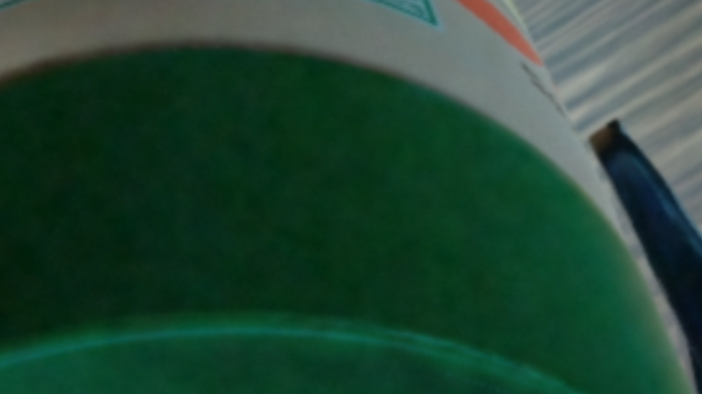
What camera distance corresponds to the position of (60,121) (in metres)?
0.083

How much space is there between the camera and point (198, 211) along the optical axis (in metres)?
0.076

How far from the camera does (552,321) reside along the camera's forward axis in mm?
79

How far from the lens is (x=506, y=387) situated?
7.5 centimetres

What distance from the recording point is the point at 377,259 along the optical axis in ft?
0.248

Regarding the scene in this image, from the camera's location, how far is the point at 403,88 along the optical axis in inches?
3.57

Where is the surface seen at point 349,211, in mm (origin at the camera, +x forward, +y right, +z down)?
(78, 0, 1)

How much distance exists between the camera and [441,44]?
0.324 ft

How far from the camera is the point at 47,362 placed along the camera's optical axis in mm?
70

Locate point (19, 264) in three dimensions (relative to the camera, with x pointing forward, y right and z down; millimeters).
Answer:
(74, -16, 3)

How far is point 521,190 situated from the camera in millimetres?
89
